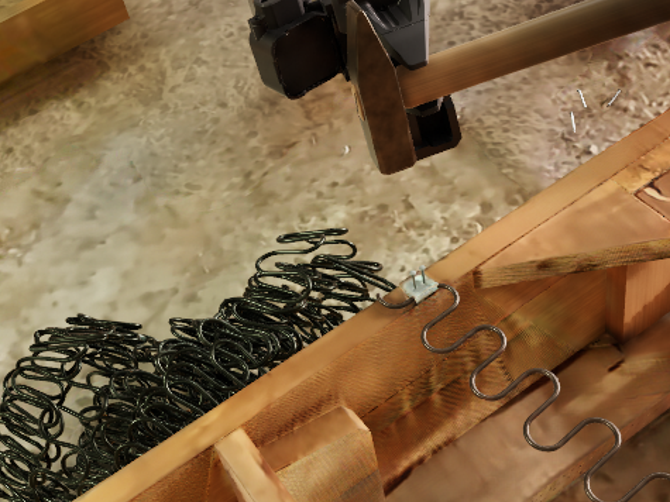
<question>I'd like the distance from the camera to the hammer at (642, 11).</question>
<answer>I'd estimate 26.3 in.</answer>
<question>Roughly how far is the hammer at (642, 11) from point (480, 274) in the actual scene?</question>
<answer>It comes to 8.4 in.</answer>
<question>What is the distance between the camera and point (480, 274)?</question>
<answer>I'd say 31.0 in.</answer>
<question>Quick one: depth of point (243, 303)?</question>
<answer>Estimated at 32.5 in.</answer>
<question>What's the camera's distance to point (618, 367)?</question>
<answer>The camera is 36.9 in from point (618, 367).</answer>
